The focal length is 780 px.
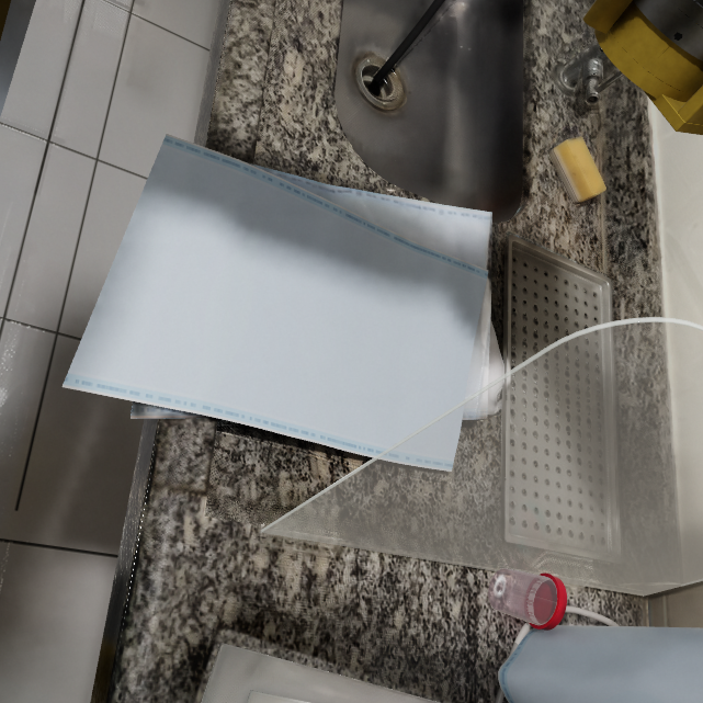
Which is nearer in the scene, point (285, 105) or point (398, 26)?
point (285, 105)

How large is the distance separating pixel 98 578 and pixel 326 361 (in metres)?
0.939

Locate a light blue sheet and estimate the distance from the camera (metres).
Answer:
(182,319), 0.648 metres

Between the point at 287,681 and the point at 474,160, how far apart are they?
0.758m

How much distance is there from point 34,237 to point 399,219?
994 mm

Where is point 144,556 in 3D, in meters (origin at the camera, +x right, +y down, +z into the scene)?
(-0.158, 0.156, 0.586)

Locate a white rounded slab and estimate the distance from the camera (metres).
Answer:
(220, 687), 0.585 metres

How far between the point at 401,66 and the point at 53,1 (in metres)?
0.989

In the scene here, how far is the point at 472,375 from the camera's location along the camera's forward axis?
0.835 metres

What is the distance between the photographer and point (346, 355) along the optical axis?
73.8cm

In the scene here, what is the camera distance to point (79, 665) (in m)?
1.376

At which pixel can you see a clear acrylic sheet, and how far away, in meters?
(667, 492), 0.581 meters

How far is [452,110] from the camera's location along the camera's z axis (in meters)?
1.160

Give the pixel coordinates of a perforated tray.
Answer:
[603, 314]

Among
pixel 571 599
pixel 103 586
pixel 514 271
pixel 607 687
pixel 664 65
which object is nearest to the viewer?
pixel 664 65

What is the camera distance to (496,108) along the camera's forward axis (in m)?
1.100

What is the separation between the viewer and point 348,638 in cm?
65.7

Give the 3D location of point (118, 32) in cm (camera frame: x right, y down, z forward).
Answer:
(-53.1, -72.8, 179.4)

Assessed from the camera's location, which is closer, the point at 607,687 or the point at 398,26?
the point at 607,687

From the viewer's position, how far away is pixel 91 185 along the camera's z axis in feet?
5.417

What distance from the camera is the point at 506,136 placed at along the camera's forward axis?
1063mm

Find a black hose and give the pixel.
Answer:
(423, 19)
